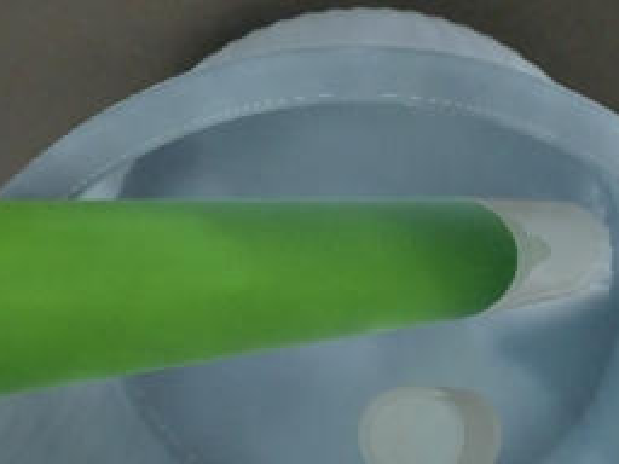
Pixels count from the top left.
Looking at the green pen at (x=18, y=279) and the spot at (x=412, y=124), the camera sits closer to the green pen at (x=18, y=279).
The picture puts the spot at (x=542, y=88) at a depth of 12.5 centimeters.
The picture puts the spot at (x=431, y=61) at a depth of 12.5 centimeters.
The distance separating the spot at (x=59, y=124) and the green pen at (x=18, y=279) is roughly 12.1 centimeters.
From the spot at (x=542, y=88) to the spot at (x=250, y=293) it is 3.2 centimeters.
For the spot at (x=211, y=310) versus the spot at (x=378, y=122), the deeper object is the spot at (x=378, y=122).
The distance between the lens and the spot at (x=59, y=124) is 22.4 centimeters.
